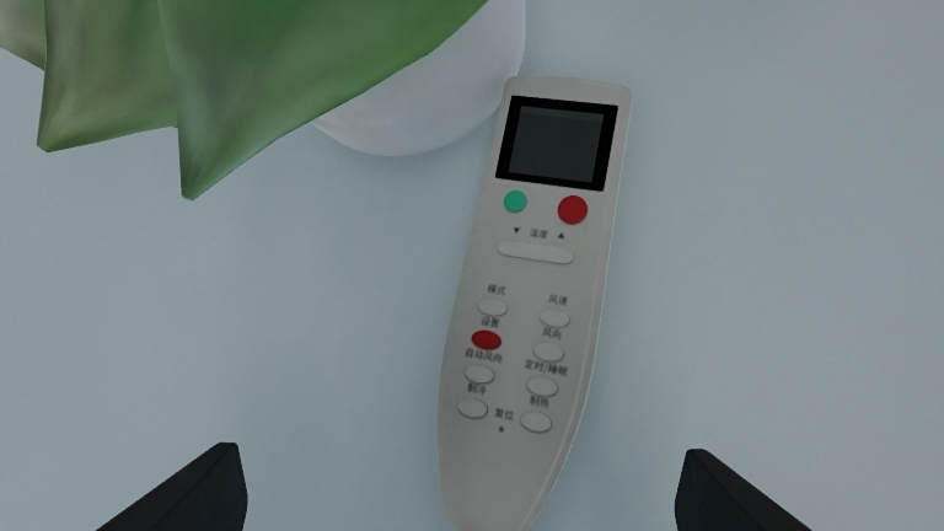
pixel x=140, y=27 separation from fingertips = 9.2 cm
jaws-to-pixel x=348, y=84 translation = 1.6 cm left; 6.0 cm up; 1.5 cm forward
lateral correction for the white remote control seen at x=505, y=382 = 1.1 cm right
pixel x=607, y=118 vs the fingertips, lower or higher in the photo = Higher
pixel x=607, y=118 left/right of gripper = Right
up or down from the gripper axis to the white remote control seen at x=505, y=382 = Down
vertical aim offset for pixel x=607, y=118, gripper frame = 3.0 cm up
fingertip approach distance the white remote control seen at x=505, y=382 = 6.1 cm
